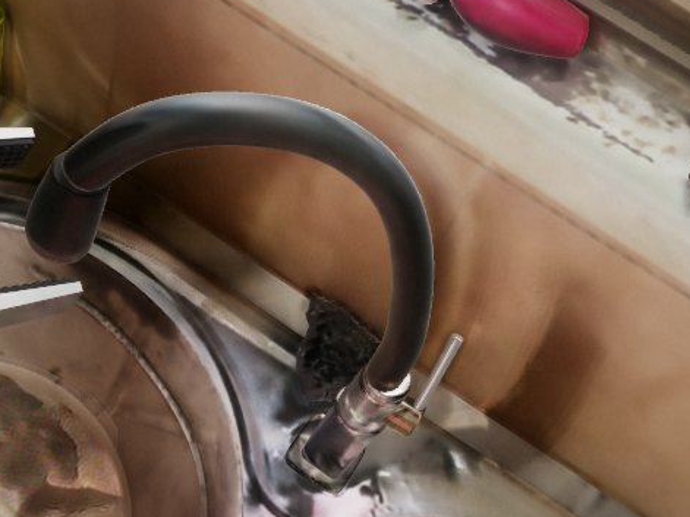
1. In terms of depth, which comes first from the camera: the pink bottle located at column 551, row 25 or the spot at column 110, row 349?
pink bottle located at column 551, row 25
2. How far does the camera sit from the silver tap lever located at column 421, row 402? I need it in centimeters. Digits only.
60.0
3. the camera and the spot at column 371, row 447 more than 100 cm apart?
no
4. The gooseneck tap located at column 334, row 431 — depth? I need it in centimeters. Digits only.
63.5
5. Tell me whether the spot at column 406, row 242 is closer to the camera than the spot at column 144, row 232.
yes
